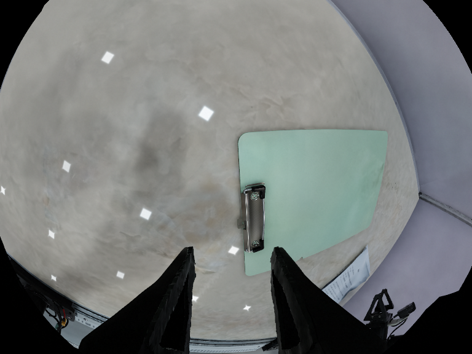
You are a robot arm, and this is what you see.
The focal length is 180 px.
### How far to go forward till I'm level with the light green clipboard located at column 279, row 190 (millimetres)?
120

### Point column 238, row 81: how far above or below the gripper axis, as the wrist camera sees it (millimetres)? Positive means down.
-95

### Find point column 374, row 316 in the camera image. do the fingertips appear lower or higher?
higher

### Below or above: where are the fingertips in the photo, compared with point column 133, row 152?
below

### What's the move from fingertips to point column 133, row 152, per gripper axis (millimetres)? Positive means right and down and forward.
[-104, -32, 93]

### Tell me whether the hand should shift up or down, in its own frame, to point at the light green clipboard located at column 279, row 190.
down

